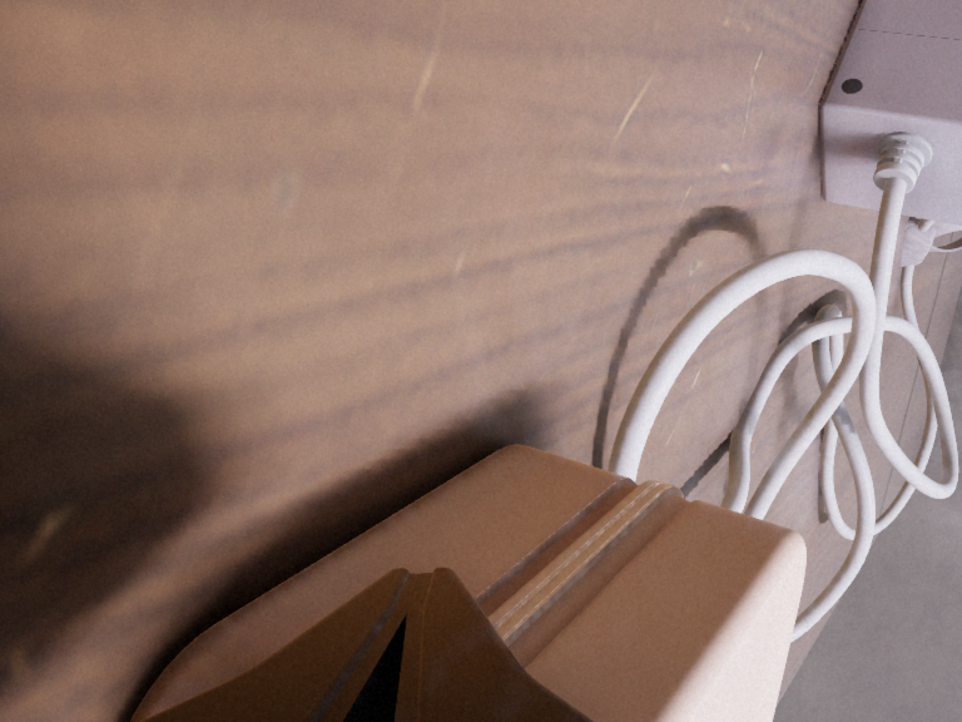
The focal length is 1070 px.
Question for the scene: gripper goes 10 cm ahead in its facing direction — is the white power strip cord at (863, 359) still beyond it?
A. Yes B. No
A.

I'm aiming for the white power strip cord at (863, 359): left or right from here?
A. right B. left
A.

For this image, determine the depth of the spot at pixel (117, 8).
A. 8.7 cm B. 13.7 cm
A.

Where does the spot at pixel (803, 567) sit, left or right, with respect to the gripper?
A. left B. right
B.

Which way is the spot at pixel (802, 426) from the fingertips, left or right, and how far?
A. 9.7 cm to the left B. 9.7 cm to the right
B.

